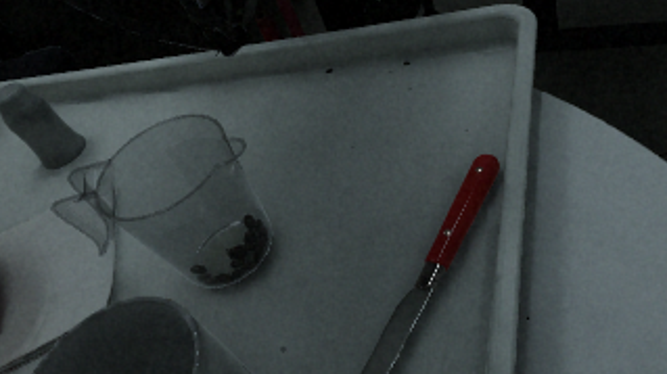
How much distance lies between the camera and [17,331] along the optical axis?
40.9cm

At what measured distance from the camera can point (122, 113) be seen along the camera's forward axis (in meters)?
0.577

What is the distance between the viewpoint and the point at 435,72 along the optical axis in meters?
0.453

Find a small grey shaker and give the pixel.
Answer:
(38, 128)

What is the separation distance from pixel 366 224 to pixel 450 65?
16.0cm

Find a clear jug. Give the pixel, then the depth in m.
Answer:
(203, 226), 0.323 m

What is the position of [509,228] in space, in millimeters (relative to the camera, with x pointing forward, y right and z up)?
(294, 94, -23)

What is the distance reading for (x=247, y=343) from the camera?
33.6 cm

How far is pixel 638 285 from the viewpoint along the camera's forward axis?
10.94 inches

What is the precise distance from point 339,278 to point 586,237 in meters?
0.145

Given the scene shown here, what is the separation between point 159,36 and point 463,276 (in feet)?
0.633

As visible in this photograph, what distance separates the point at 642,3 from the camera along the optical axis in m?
1.585

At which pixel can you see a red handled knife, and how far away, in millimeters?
(435, 264), 316 millimeters

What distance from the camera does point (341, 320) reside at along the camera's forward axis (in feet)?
1.059

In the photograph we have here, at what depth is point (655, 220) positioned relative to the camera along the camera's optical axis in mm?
300

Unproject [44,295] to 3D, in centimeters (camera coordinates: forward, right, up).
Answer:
(42.5, -20.2, -8.1)
